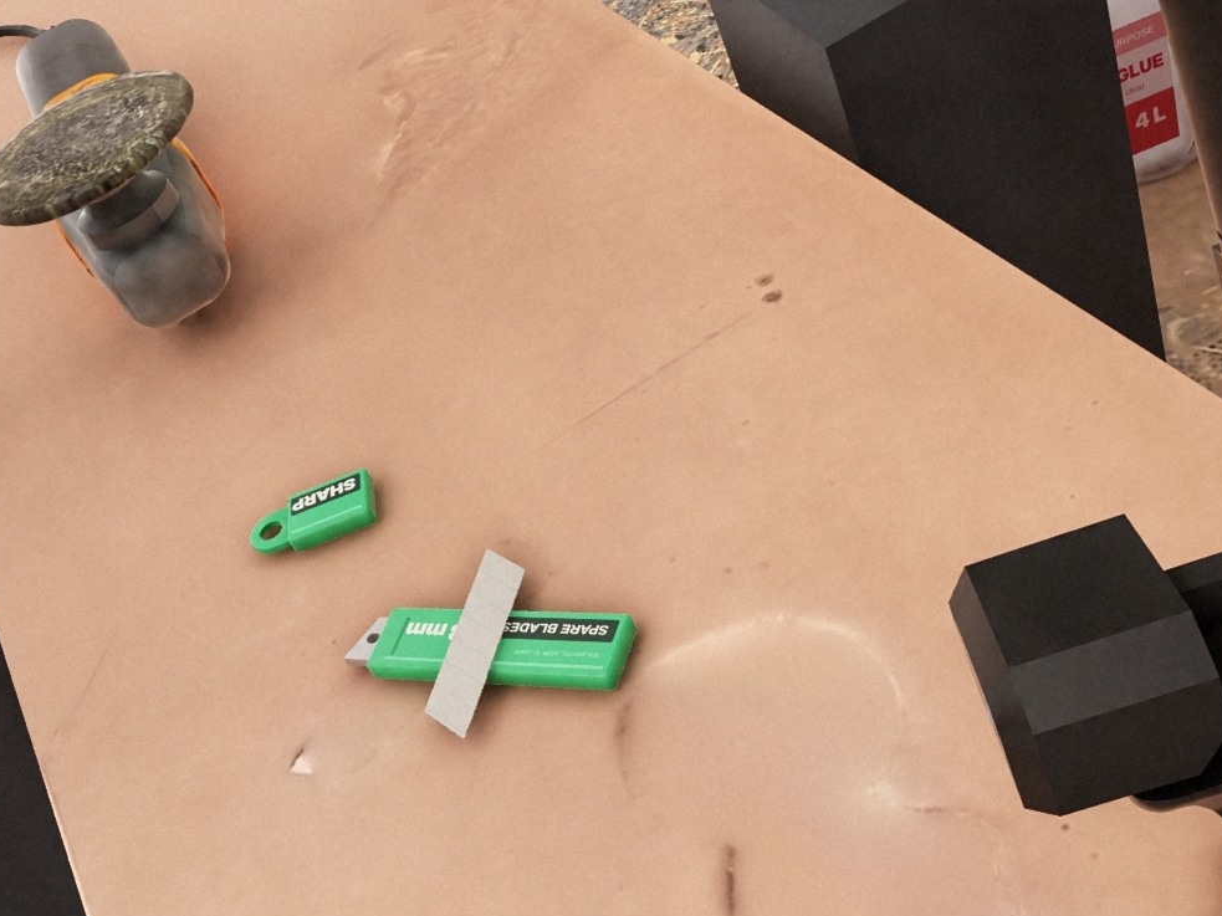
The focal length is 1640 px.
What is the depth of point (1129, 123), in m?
1.37
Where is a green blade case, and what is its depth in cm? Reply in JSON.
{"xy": [527, 653], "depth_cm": 52.8}
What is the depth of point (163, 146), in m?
0.67
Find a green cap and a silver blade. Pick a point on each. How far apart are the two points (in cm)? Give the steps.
Green cap: at (310, 521), depth ≈ 61.4 cm
Silver blade: at (468, 658), depth ≈ 53.3 cm
Offset in the image plane ≈ 7.8 cm
Depth offset = 61.4 − 53.3 = 8.1 cm
Straight-line distance = √(offset in the image plane² + depth offset²) = √(7.8² + 8.1²) = 11.2 cm
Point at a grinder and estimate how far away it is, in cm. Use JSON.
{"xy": [151, 261], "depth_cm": 70.2}
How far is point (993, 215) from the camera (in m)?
0.82
